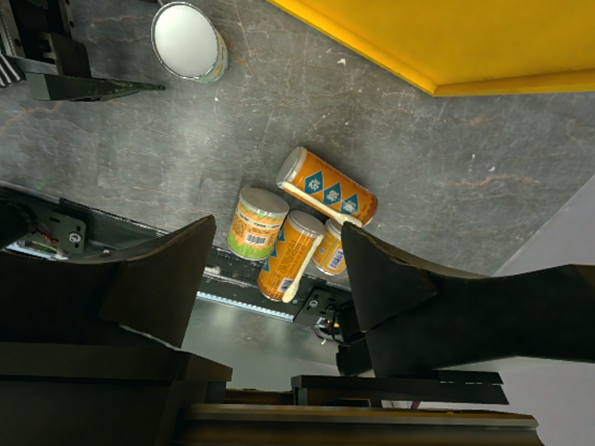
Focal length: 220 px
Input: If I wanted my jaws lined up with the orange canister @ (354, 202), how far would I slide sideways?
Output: Right: 0.102 meters.
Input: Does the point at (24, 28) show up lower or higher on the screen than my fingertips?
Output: Higher.
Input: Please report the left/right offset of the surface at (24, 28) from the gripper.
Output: Left: 0.232 meters.
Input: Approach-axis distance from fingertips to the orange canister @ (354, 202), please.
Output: 0.118 meters.
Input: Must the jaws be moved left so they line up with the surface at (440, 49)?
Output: No.
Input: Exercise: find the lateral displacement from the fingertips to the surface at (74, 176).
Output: Left: 0.326 meters.
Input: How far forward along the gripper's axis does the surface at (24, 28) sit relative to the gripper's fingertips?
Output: 0.151 meters.
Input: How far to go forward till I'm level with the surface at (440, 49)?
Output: 0.182 meters.
